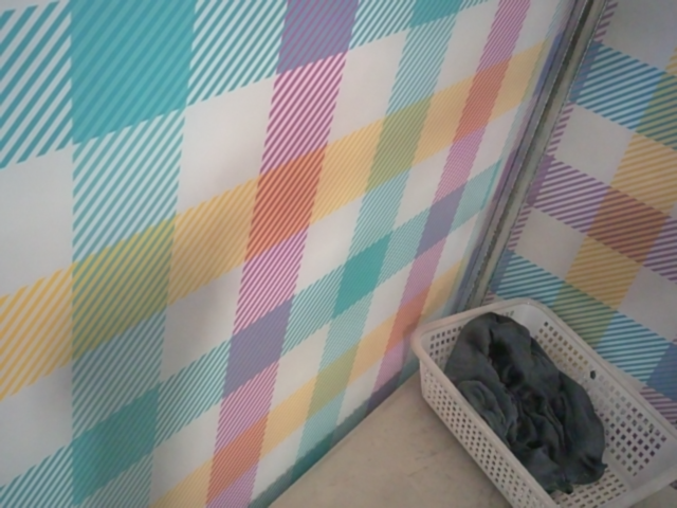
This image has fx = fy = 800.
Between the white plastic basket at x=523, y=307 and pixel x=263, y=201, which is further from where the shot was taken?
the white plastic basket at x=523, y=307
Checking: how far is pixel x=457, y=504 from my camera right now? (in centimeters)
105.5 centimetres
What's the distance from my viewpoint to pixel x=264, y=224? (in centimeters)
67.8 centimetres
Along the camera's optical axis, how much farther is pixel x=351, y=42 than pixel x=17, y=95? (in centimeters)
23.0 centimetres
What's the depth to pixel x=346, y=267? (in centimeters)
86.6 centimetres
